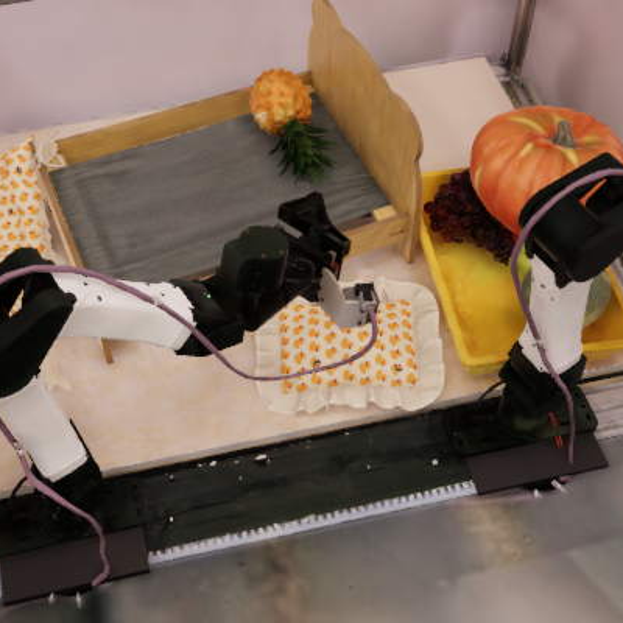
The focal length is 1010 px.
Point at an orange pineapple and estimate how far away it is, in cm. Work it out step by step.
Pixel: (278, 108)
Edge pixels: (261, 74), (317, 178)
Span in the image = sqrt((317 - 261)^2 + (178 - 74)^2) = 118 px
Physical span ≈ 19.1 cm
Depth = focal length * physical span / span in the image = 1010 * 19.1 / 118 = 163.5 cm
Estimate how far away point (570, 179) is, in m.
1.070
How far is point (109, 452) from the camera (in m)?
1.361
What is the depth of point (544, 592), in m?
1.221
